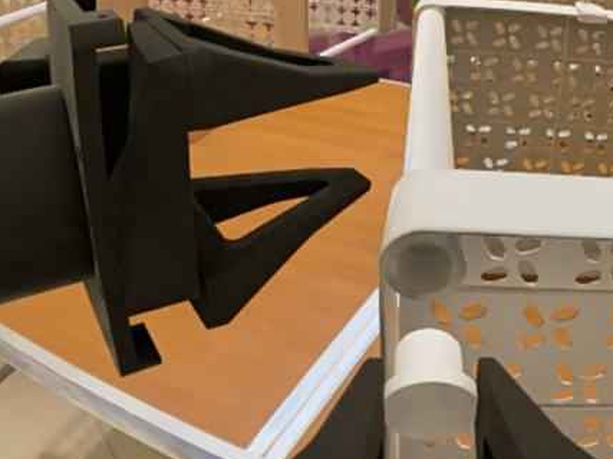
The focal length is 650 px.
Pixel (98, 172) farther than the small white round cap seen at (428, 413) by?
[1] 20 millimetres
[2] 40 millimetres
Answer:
2
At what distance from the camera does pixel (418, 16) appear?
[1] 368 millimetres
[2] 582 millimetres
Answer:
1
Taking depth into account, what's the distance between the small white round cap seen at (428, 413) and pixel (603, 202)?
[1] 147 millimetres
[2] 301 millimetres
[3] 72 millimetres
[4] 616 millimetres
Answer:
3
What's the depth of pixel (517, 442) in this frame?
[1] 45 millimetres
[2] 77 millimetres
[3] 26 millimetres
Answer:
2
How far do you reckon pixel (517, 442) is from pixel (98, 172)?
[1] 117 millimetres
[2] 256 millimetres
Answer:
1
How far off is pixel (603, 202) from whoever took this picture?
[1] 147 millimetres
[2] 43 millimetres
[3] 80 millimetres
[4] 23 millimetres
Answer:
1
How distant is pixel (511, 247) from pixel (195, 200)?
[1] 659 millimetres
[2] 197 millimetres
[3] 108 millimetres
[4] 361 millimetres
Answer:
3
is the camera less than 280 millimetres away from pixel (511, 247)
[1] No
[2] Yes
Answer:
2
